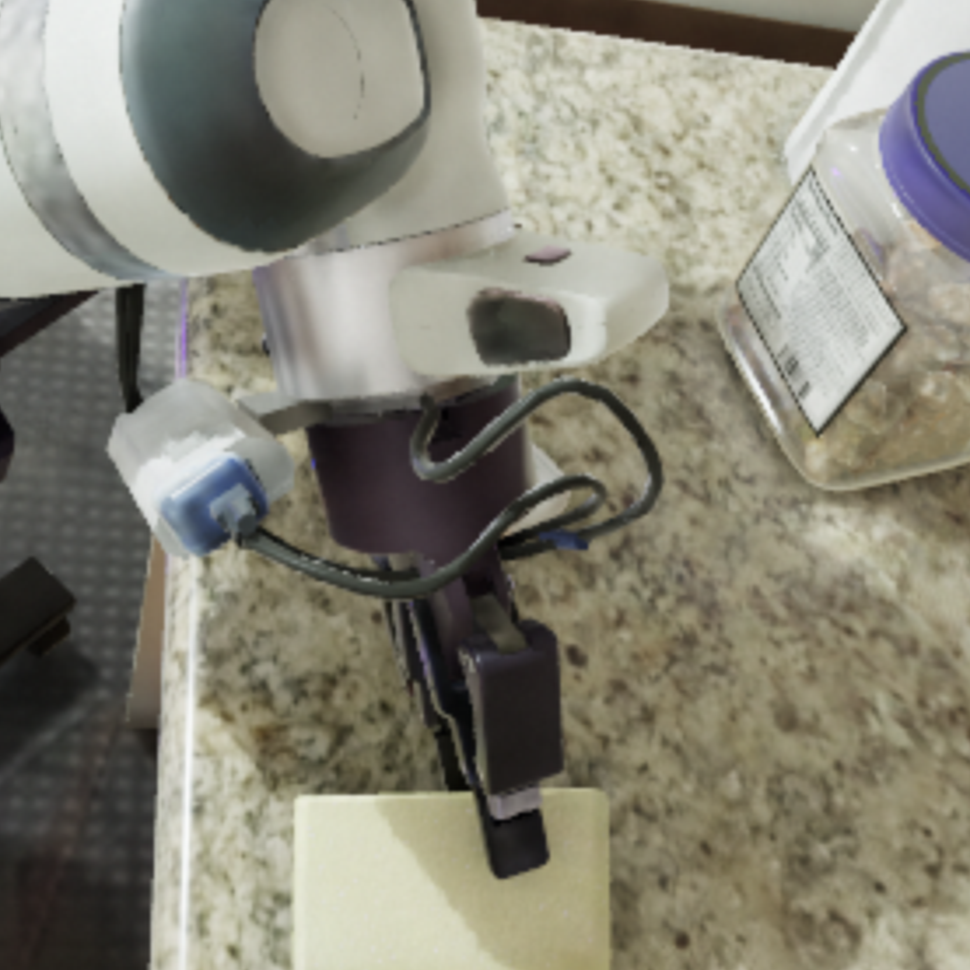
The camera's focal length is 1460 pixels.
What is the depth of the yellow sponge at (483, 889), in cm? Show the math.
Real size ~ 11.7 cm
Edge pixels: (294, 895), (608, 886)
Size in the image = sqrt((608 - 294)**2 + (895 - 886)**2) = 314 px
Depth = focal length * real size / size in the image = 1460 * 11.7 / 314 = 54.4 cm
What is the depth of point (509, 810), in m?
0.49
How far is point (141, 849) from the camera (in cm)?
151.1
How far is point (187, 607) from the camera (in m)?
0.60
